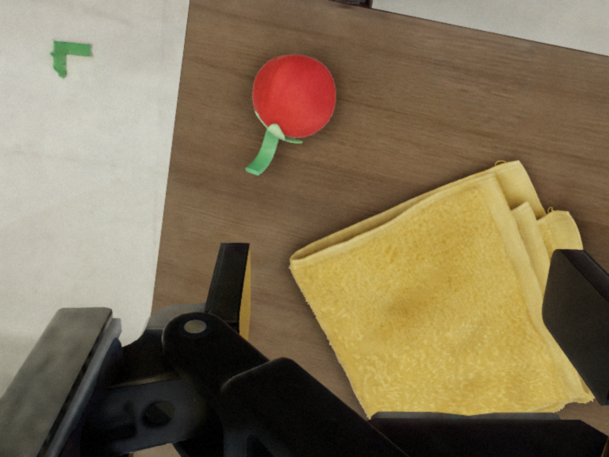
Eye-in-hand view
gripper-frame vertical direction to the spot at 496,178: Down.
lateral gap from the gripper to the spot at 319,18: Left: 0.4 in.
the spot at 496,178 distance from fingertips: 10.9 in.
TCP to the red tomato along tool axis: 8.8 in.
